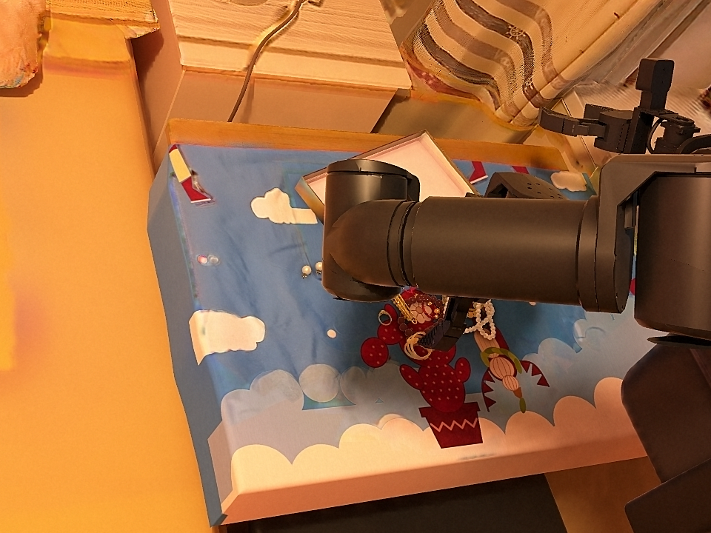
- the depth at the spot at pixel (x=498, y=88) (feet)?
- Measured from the camera, the spot at pixel (x=498, y=88) is 6.4 ft away.
- What distance separates the spot at pixel (x=704, y=260) from the spot at pixel (x=418, y=126) (feet)?
- Between the spot at pixel (x=704, y=260) and the spot at pixel (x=418, y=126), the distance is 4.9 ft.
- Give me the depth of the spot at pixel (x=418, y=126). In feet, please.
- Relative to the camera, the spot at pixel (x=418, y=126) sits at a depth of 6.8 ft.
- Estimate how far from the lens the spot at pixel (x=704, y=260) is. In feet, please.
- From the lens, the spot at pixel (x=704, y=260) is about 2.0 ft away.
- Out of the spot at pixel (x=573, y=243) and the spot at pixel (x=329, y=396), which is closer in?
- Comparing the spot at pixel (x=573, y=243) with the spot at pixel (x=329, y=396), the nearer to the camera is the spot at pixel (x=573, y=243).
- What distance is the spot at pixel (x=178, y=231) from the camera at (feet)?
- Along the camera's viewing axis, the spot at pixel (x=178, y=231) is 4.2 ft out.
- how far away is the spot at pixel (x=475, y=440) from the camera in this shot
In feet, please.
- From where the picture was taken, the spot at pixel (x=475, y=440) is about 4.2 ft away.
